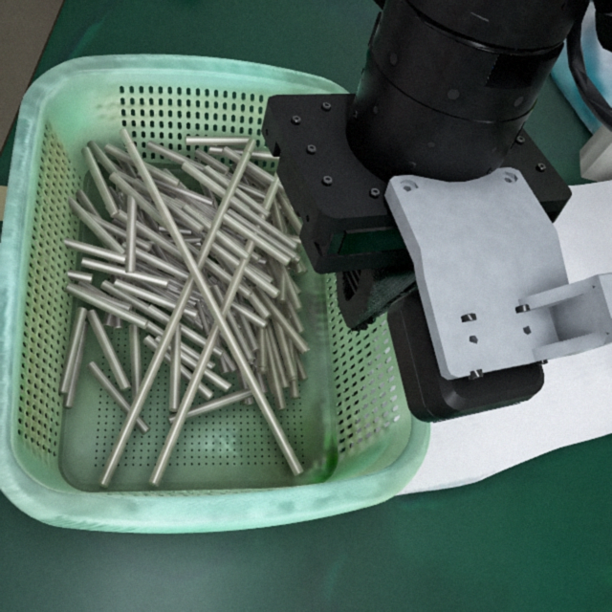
<question>Tell me how far into the scene the spot at (140,517) sits, measured from the camera. Use centimetres. Tell me briefly.</question>
<answer>Approximately 34.7 cm.</answer>
<question>Tell me how far into the scene the silver rod at (175,425) sits, measured from the camera. Use centimetres. Tell me briefly.</question>
<answer>Approximately 43.5 cm.</answer>
<question>Tell me how far into the scene the spot at (224,342) sits, measured from the camera. Use centimetres. Tell me briefly.</question>
<answer>Approximately 48.1 cm.</answer>
<question>Tell me how far into the scene the spot at (337,248) sits, measured from the camera. Use centimetres. Tell me briefly.</question>
<answer>Approximately 25.1 cm.</answer>
<question>Tell me how far into the scene the spot at (540,82) sits, measured from the camera. Use centimetres. Tell me briefly.</question>
<answer>Approximately 23.3 cm.</answer>
<question>Tell me how far into the scene the spot at (451,471) sits, measured from the camera. Use centimetres. Tell me briefly.</question>
<answer>Approximately 47.3 cm.</answer>
<question>The spot at (225,353) is how far from the camera? Use centimetres. Tell me briefly.</question>
<answer>47.6 cm from the camera.</answer>
